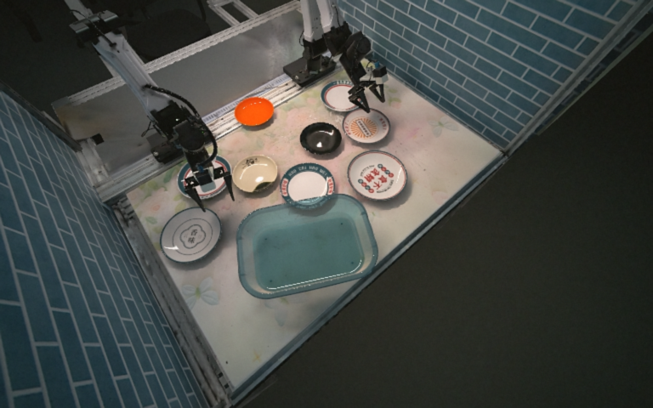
The true width of the orange plate at (x=261, y=109) is 15.1 cm.
In this image, the depth of the black plate at (x=309, y=140) is roughly 98.6 cm.
The 3D distance between the black plate at (x=309, y=140) and the cream plate at (x=266, y=171) comes to 19.9 cm.
Measured along its longest side, the teal plastic bin at (x=305, y=233) is about 36.7 cm.
Edge to edge, the cream plate at (x=266, y=171) spans about 15.0 cm.
